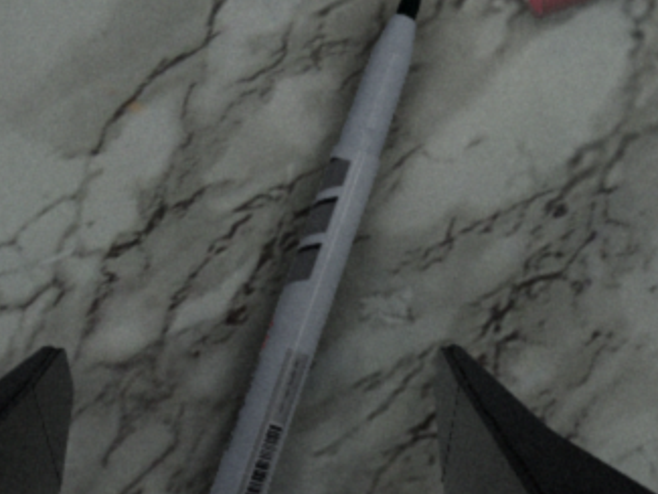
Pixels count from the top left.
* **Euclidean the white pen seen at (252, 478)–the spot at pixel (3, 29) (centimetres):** 11
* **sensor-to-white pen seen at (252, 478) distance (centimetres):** 20
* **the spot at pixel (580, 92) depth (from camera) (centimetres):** 22
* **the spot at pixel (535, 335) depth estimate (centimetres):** 22
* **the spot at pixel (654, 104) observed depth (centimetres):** 22
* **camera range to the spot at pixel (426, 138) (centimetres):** 22
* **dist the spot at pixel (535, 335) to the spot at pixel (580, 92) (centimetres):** 5
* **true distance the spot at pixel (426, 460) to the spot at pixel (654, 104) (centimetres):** 9
